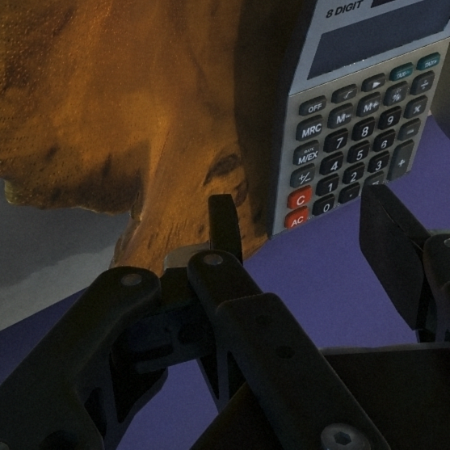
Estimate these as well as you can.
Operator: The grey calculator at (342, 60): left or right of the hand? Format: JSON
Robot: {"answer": "right"}
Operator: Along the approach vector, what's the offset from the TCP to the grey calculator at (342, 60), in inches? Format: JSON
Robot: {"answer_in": 3.2}
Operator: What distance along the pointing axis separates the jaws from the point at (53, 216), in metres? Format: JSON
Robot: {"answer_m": 0.063}
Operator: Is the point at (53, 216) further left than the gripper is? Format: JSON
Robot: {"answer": true}
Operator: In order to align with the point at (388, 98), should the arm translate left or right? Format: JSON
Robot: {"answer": "right"}
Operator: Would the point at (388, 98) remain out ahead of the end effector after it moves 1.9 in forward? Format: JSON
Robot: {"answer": true}
